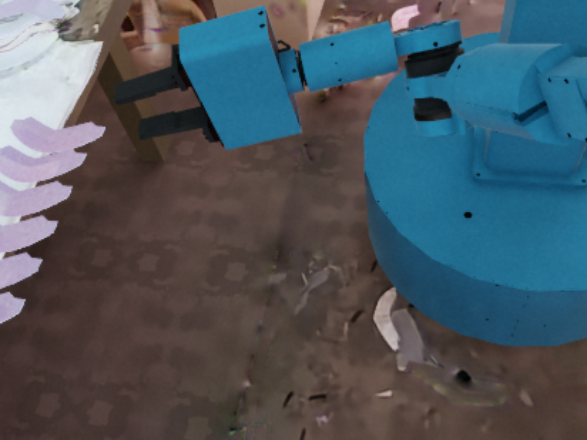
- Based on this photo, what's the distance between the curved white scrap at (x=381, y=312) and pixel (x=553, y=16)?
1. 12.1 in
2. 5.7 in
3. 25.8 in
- 3. 25.8 in
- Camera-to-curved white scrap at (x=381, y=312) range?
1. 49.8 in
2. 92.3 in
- 1. 49.8 in
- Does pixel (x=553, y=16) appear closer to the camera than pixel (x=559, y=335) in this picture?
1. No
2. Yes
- 2. Yes
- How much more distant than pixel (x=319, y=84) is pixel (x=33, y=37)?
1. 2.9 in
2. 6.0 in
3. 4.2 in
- 2. 6.0 in
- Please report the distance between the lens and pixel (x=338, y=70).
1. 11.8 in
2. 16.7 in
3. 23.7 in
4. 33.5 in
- 3. 23.7 in
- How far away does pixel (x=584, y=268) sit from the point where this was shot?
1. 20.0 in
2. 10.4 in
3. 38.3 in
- 3. 38.3 in
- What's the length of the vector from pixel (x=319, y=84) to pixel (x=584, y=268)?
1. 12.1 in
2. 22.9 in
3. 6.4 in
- 2. 22.9 in
